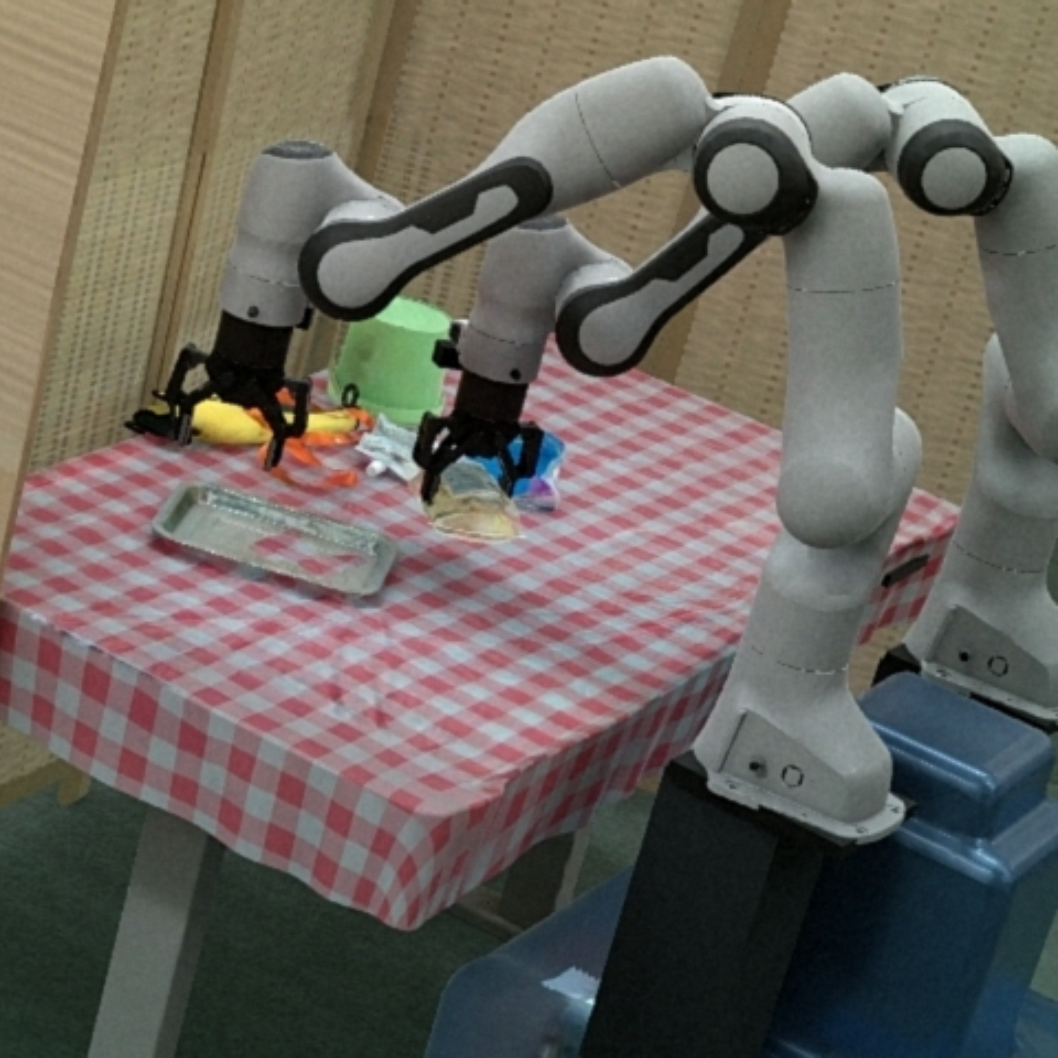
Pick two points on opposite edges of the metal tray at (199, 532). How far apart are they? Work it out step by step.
Actual size ≈ 25.6 cm
Opposite edges: (163, 507), (387, 573)
Size in the image = √((387 − 163)² + (573 − 507)²) = 234 px
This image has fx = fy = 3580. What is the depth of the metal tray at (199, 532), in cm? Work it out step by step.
Distance from the camera = focal length × actual size ÷ size in the image = 3580 × 25.6 ÷ 234 = 391.7 cm
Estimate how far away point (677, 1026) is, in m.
3.68
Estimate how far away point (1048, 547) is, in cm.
396.0
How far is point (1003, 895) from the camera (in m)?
3.71
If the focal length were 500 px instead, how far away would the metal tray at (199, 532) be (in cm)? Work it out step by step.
Distance from the camera = focal length × actual size ÷ size in the image = 500 × 25.6 ÷ 234 = 54.7 cm
